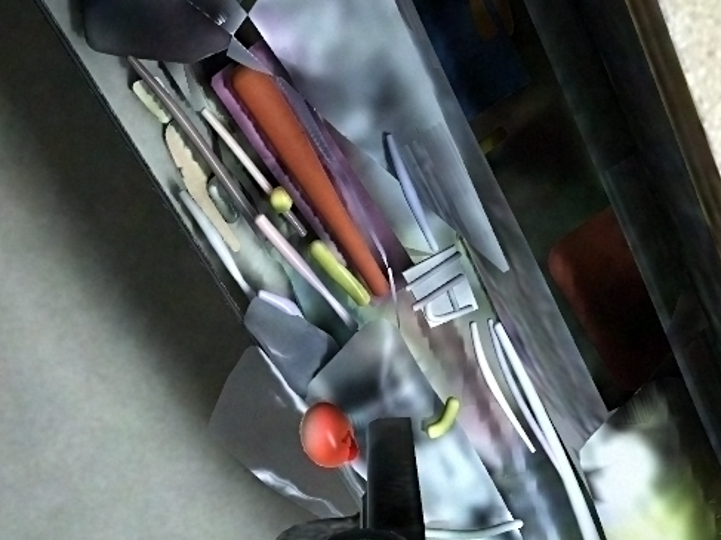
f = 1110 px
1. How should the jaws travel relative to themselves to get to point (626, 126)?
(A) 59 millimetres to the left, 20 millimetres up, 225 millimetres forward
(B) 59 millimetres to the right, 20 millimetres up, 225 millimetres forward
B
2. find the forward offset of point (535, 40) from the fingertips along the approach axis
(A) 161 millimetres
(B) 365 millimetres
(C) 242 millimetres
B
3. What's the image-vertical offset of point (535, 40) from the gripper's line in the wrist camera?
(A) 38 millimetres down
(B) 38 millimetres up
B
